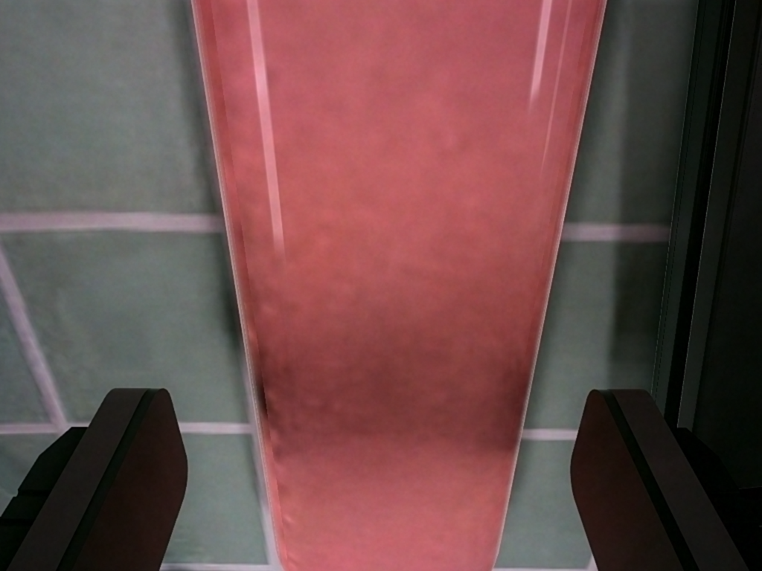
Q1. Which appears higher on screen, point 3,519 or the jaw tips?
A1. The jaw tips are higher in the camera image.

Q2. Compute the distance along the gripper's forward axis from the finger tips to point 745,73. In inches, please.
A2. 0.3 inches.

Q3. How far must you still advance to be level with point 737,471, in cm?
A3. I'd say 0.5 centimetres.

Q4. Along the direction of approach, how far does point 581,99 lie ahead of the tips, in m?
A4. Around 0.005 metres forward.

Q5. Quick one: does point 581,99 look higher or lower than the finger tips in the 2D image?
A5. Point 581,99 is higher in the 2D image.

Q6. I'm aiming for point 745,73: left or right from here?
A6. Hmm, right.

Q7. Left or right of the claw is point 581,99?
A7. Pretty sure it's right.

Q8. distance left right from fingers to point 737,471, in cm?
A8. Maybe 6.1 centimetres to the right.

